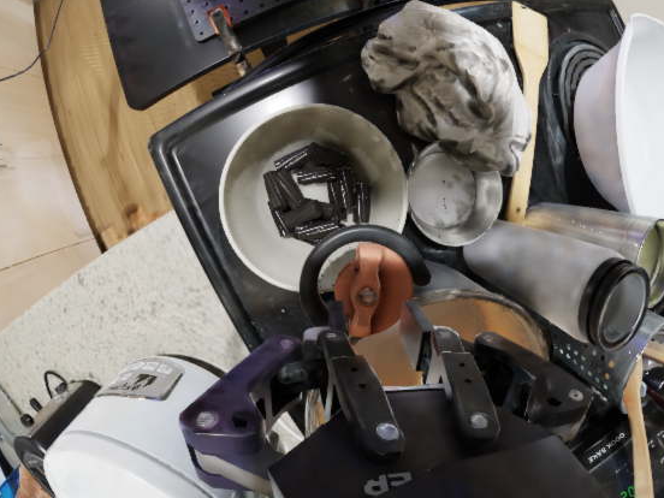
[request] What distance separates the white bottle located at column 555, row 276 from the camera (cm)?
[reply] 19.4cm
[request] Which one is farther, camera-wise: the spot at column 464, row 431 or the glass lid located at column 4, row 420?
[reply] the glass lid located at column 4, row 420
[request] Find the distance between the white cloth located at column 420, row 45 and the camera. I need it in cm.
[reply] 23.8cm
